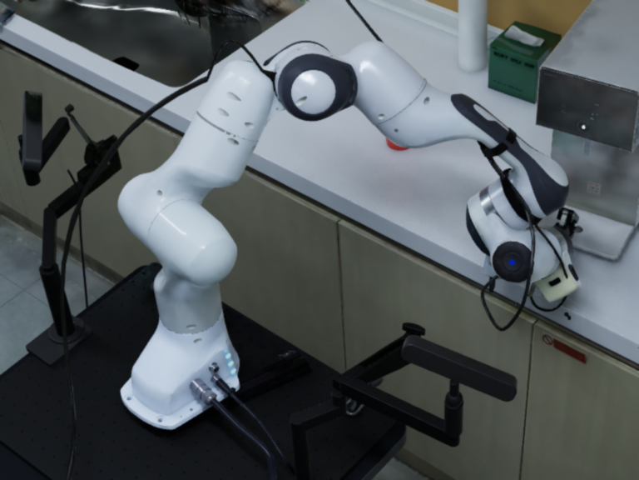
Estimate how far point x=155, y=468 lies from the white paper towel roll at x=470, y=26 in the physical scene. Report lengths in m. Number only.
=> 1.18
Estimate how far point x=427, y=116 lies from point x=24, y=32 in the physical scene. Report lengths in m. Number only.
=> 1.38
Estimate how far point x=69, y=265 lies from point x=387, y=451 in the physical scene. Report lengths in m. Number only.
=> 1.72
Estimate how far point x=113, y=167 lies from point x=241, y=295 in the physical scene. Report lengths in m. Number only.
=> 0.65
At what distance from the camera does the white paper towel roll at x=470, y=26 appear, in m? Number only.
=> 2.72
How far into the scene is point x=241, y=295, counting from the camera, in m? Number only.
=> 3.03
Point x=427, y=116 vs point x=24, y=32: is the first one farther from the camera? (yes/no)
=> no
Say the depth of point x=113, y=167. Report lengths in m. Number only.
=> 2.48
